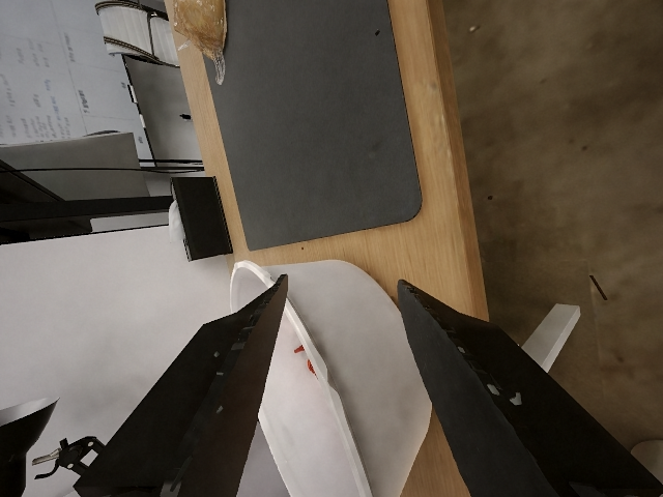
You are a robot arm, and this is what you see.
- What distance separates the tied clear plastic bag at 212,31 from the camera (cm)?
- approx. 32 centimetres
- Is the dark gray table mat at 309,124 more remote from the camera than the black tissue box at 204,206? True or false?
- false
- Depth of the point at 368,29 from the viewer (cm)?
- approx. 15 centimetres
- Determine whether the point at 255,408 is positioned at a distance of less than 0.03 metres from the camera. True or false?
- false
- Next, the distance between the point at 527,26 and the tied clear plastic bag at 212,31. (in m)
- approx. 0.80 metres
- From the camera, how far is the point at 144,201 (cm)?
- approx. 67 centimetres
